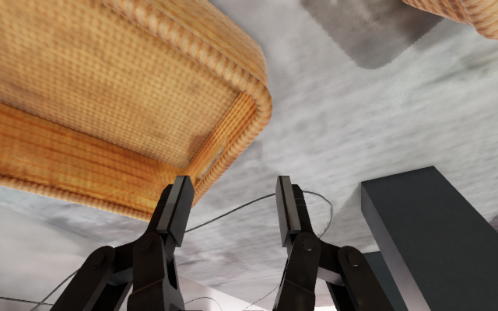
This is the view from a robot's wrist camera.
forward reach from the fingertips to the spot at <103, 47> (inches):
7.3
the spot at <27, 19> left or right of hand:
left
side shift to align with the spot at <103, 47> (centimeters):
left by 17.0
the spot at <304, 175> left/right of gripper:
right
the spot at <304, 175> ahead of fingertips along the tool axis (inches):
7.7
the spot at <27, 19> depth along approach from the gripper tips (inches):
7.2
